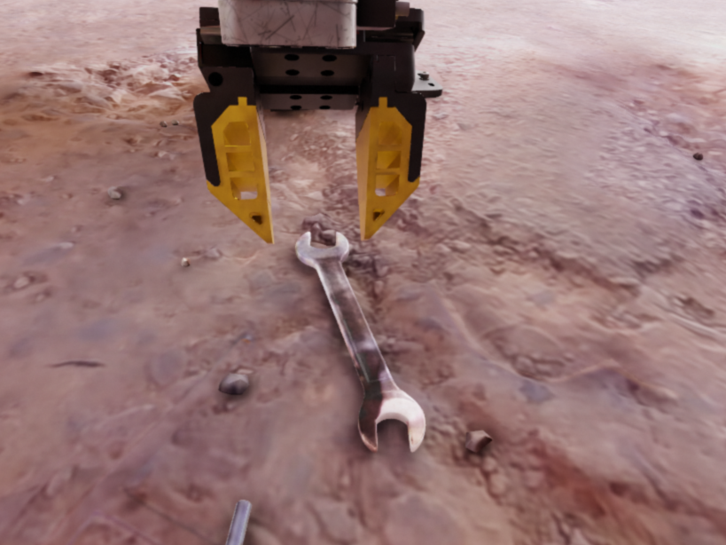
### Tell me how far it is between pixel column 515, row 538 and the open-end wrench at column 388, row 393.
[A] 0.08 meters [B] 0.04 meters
A

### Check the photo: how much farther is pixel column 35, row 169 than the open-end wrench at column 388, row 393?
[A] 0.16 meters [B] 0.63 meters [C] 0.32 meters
A

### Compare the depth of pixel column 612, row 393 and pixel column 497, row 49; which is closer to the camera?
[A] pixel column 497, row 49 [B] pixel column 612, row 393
B

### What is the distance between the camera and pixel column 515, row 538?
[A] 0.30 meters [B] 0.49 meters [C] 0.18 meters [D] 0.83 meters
C

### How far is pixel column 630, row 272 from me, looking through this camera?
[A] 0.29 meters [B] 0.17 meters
A

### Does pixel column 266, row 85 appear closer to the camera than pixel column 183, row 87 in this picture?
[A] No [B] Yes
B

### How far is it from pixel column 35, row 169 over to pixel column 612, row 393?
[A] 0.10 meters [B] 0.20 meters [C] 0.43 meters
C

